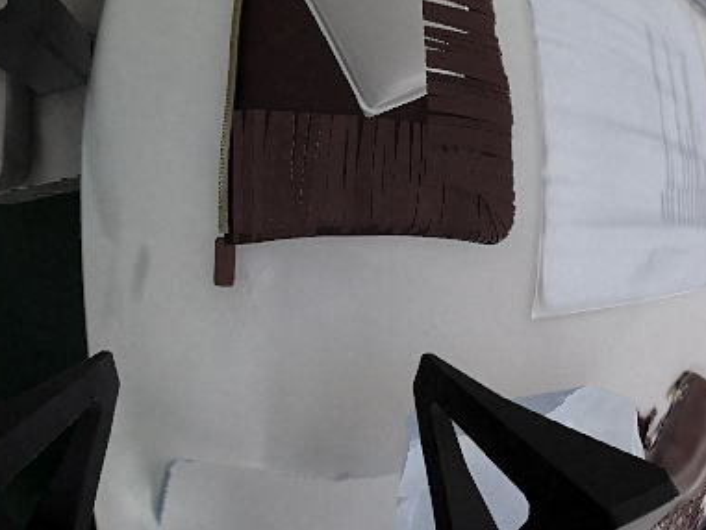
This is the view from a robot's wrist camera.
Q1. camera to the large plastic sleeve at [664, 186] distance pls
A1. 12.7 inches

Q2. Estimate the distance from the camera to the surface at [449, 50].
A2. 8.5 inches

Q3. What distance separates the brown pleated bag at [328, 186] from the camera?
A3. 8.5 inches

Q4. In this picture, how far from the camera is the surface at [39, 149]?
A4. 24.7 inches

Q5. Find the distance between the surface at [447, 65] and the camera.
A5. 8.5 inches

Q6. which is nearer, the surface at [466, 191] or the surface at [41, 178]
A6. the surface at [466, 191]

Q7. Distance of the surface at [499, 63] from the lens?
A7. 8.9 inches

